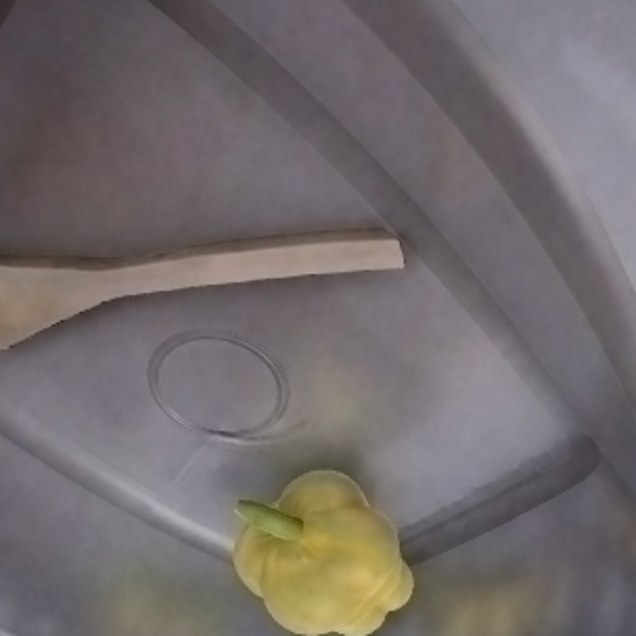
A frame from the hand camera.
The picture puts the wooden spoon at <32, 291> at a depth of 10.2 cm.
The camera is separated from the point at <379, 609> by 13.7 cm.
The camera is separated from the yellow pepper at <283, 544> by 11.8 cm.
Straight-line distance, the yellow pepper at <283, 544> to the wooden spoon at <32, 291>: 9.4 cm.
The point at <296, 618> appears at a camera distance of 10.5 cm.
